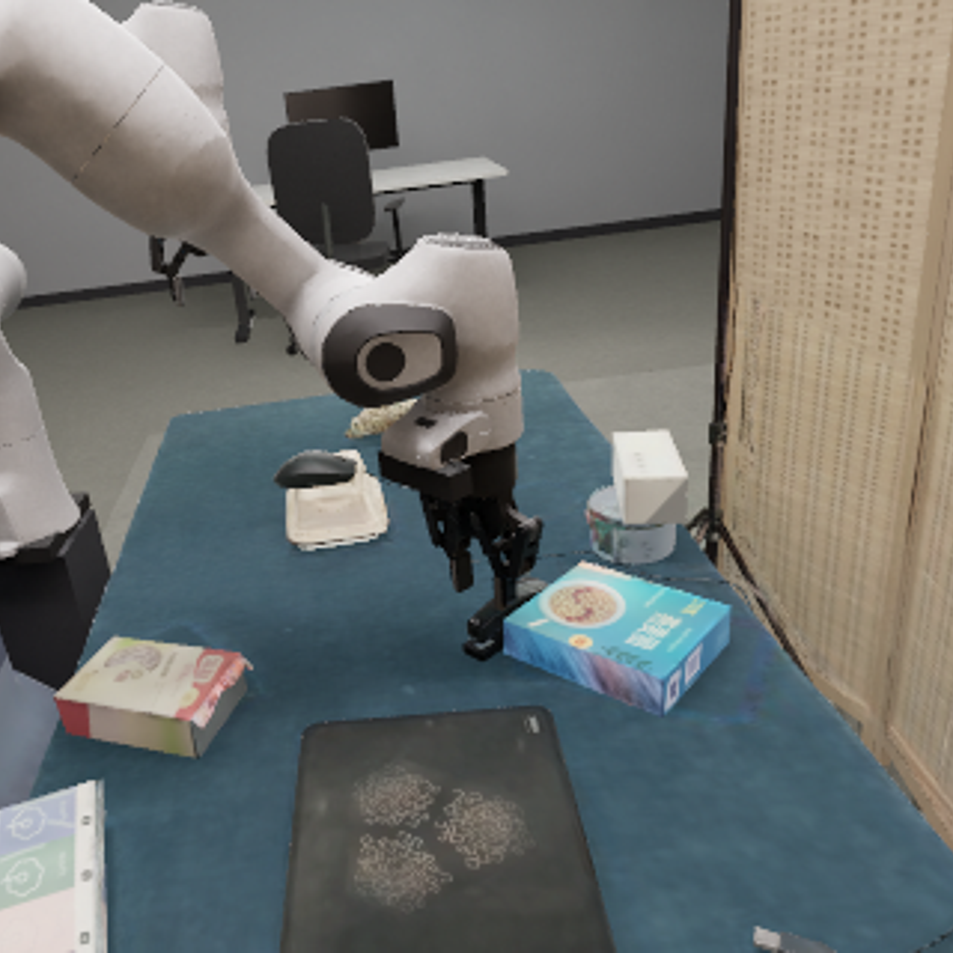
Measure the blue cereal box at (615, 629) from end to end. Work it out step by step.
True size ~ 17.4 cm
Endpoints: (533, 597), (708, 666)
Size in the image = sqrt((708 - 533)**2 + (666 - 597)**2) = 188 px
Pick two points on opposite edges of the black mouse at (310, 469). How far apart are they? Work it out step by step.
True size ~ 9.9 cm
Endpoints: (279, 469), (356, 469)
Size in the image = 356 - 279 = 77 px
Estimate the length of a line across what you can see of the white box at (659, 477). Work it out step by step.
True size ~ 8.2 cm
Endpoints: (613, 477), (687, 477)
Size in the image = 687 - 613 = 74 px
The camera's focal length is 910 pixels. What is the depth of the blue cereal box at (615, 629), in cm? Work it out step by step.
Distance from the camera = focal length * true size / size in the image = 910 * 17.4 / 188 = 84.2 cm
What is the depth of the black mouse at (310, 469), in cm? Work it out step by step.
Distance from the camera = focal length * true size / size in the image = 910 * 9.9 / 77 = 117.0 cm
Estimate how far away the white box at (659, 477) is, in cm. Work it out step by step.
Distance from the camera = focal length * true size / size in the image = 910 * 8.2 / 74 = 100.8 cm
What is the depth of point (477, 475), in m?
0.803
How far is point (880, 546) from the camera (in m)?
1.612
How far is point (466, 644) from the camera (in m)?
0.920
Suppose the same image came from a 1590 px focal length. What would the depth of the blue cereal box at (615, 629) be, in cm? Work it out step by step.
Distance from the camera = focal length * true size / size in the image = 1590 * 17.4 / 188 = 147.2 cm
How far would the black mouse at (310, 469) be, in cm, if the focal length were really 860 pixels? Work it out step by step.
Distance from the camera = focal length * true size / size in the image = 860 * 9.9 / 77 = 110.6 cm
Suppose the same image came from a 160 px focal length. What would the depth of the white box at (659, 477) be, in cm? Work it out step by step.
Distance from the camera = focal length * true size / size in the image = 160 * 8.2 / 74 = 17.7 cm
